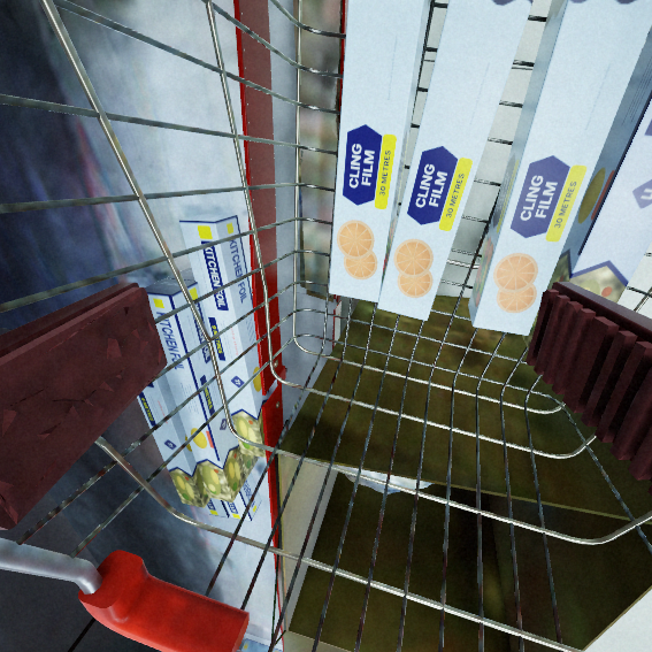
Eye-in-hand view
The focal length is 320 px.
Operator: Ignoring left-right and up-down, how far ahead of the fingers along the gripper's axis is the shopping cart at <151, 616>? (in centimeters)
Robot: 1.6 centimetres.
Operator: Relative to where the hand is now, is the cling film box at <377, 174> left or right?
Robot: For the cling film box at <377, 174>, it's right.
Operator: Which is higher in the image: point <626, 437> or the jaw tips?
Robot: The jaw tips are higher in the image.
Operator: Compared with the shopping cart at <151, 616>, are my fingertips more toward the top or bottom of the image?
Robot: The fingertips are nearer the top of the image than the shopping cart at <151, 616>.
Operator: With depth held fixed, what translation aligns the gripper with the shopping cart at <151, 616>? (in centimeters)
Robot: Translate 10.9 centimetres left and 18.0 centimetres down.
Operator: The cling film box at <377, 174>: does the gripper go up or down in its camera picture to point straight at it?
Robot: Up from the camera's view.
